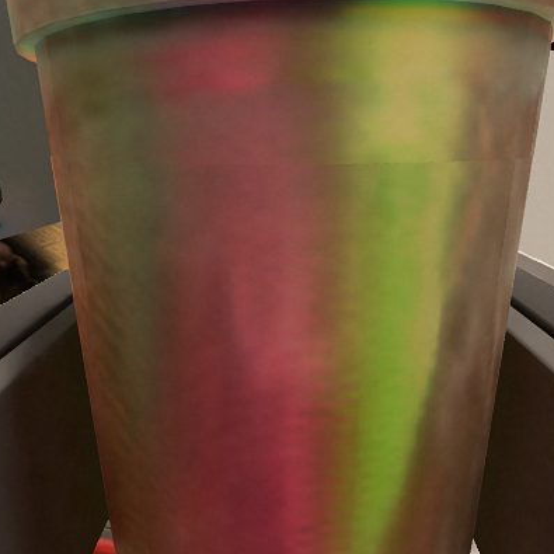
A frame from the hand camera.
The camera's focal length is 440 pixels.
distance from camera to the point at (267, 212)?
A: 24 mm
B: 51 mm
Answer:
A
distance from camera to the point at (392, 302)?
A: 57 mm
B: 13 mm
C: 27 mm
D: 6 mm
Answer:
C
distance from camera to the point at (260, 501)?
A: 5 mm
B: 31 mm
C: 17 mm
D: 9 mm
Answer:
B
